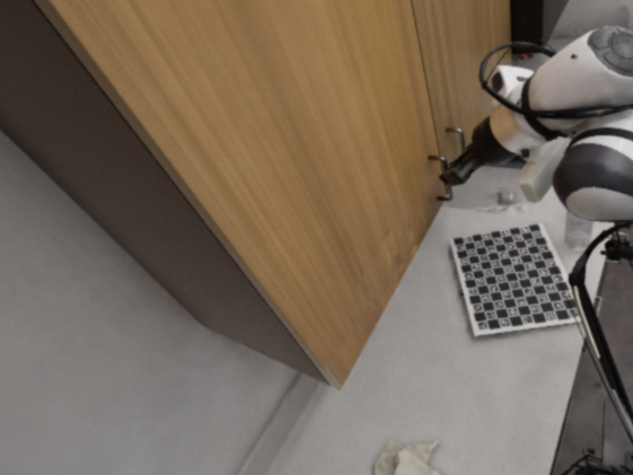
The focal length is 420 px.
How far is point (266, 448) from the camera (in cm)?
109.7
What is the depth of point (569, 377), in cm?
103.9
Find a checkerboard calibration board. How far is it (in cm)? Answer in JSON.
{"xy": [515, 271], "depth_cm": 127.0}
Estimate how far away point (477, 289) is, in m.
1.26
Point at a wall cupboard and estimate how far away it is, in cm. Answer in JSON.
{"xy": [84, 135], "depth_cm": 40.2}
